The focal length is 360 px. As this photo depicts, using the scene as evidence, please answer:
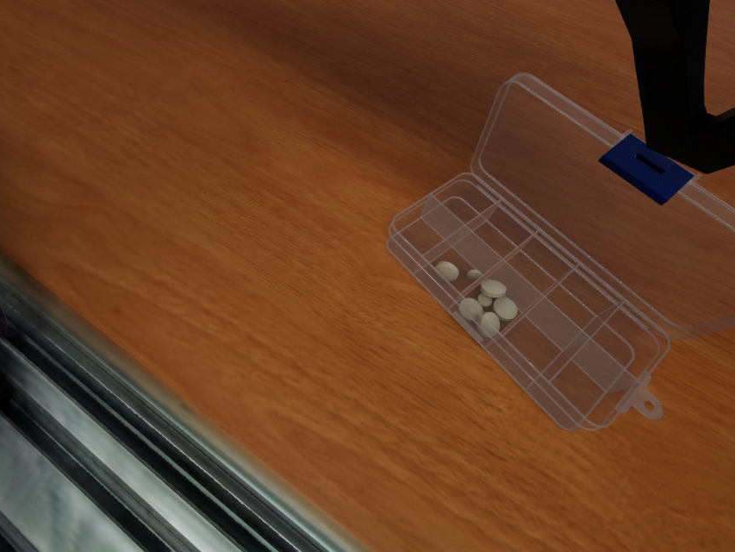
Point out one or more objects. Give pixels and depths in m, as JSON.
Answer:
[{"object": "clear plastic pill case", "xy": [565, 200], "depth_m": 0.181}]

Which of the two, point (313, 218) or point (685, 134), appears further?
point (313, 218)

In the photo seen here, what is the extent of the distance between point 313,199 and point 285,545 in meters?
0.166

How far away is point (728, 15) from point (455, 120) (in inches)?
13.91

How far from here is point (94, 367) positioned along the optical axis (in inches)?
6.41

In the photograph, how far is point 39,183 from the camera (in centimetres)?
18.7

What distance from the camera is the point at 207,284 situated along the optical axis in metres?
0.174

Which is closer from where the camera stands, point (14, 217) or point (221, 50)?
point (14, 217)

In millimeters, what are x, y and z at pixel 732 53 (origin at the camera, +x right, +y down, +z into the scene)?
(324, -199, 350)

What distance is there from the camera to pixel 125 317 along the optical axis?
0.160 m

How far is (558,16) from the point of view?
1.134 ft

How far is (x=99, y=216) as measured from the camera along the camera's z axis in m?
0.183

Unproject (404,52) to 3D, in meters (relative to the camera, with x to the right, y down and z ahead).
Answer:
(0.028, -0.177, 0.290)

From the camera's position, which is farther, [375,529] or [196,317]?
[196,317]

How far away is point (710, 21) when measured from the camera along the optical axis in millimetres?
375

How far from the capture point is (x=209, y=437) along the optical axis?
0.151m

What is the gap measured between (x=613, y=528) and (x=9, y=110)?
0.382 meters

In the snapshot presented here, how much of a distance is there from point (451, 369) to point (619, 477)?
79 mm
